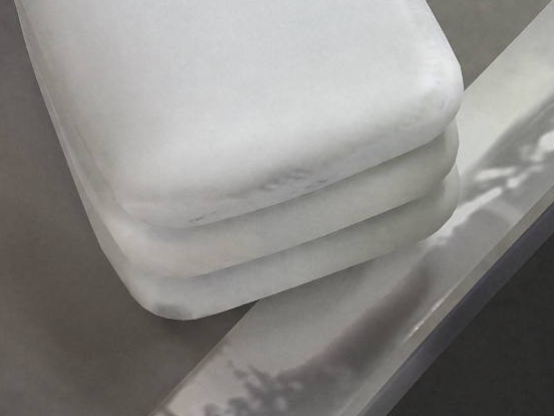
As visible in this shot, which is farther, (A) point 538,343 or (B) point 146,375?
(A) point 538,343

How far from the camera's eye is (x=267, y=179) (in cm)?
135.8

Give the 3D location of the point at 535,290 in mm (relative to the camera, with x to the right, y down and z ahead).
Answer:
(259, 83, 2417)

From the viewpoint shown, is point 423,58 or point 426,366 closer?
point 423,58

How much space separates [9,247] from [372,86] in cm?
30.2

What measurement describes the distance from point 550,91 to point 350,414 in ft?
0.930

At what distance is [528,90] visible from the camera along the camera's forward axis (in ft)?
5.285

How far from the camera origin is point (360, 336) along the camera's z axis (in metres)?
1.500

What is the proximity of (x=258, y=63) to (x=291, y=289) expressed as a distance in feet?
0.582

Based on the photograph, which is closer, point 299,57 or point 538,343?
point 299,57

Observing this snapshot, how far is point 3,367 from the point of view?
1.497m

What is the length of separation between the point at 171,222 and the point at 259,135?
0.070m

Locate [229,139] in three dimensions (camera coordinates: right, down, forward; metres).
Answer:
(-0.027, -0.039, 1.371)

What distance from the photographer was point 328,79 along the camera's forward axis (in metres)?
1.386

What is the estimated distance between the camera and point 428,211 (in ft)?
4.787

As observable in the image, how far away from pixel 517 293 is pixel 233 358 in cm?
96.0

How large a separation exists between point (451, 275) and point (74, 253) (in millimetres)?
241

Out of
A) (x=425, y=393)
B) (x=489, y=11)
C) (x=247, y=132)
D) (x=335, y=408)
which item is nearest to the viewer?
(x=247, y=132)

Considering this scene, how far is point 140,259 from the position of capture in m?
1.412

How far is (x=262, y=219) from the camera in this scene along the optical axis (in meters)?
1.400

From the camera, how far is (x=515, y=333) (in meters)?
2.388

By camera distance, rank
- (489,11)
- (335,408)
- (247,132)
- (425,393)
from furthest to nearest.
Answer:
(425,393)
(489,11)
(335,408)
(247,132)

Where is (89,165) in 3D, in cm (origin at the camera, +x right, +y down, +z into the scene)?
(-11.3, -2.6, 145.4)
